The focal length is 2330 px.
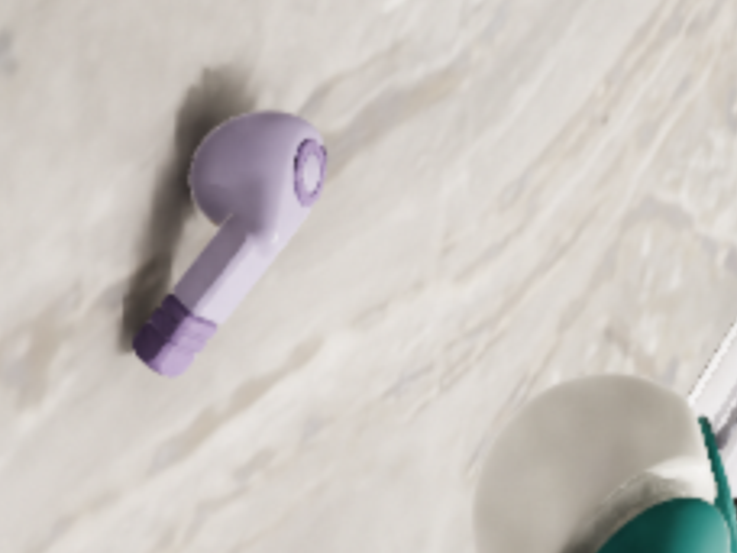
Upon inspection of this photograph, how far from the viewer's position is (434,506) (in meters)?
0.310

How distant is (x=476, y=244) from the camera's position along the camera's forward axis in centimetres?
30.4

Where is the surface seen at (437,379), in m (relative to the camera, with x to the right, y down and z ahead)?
(0.009, 0.013, 0.304)

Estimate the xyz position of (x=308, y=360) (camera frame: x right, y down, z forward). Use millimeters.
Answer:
(-7, 10, 281)

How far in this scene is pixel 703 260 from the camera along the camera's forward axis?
1.163ft

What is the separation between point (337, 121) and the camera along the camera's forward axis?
10.84 inches

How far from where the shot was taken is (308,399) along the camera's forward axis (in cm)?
28.3

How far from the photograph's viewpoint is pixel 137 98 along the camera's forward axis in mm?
247

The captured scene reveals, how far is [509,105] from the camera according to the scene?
30.3 centimetres

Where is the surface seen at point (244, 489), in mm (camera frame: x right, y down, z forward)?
(-15, 25, 277)

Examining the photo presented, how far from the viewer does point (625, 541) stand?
4.09 inches

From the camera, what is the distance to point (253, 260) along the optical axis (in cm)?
24.9
